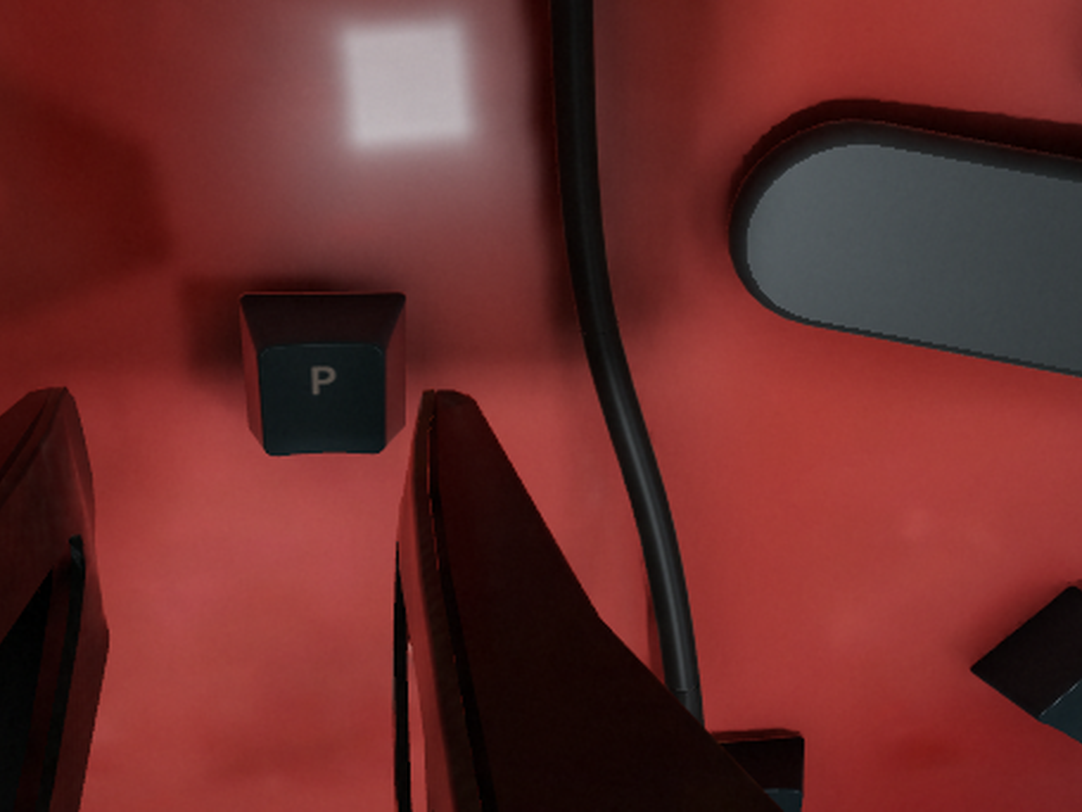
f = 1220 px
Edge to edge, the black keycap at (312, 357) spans 1.7 centimeters.
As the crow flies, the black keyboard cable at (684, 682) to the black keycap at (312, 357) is 6.1 centimeters.
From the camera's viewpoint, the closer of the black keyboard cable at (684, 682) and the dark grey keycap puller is the dark grey keycap puller.
